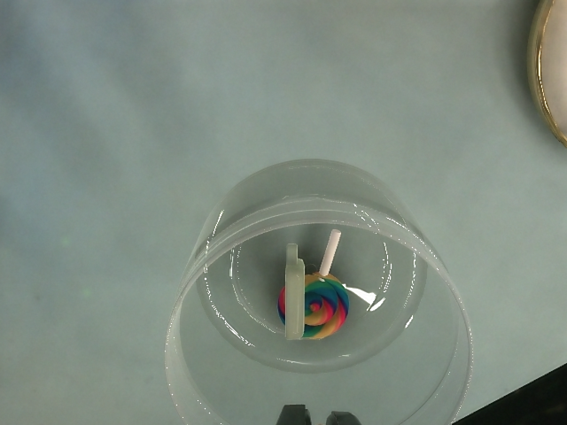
Hey, is the rainbow swirl lollipop within 200mm of your fingertips right now?
Yes
The ice lolly, left or right of the fingertips, and how much? (Unit: millimetres)
2 left
Depth reading at the ice lolly? (Unit: millimetres) Digits only.
195
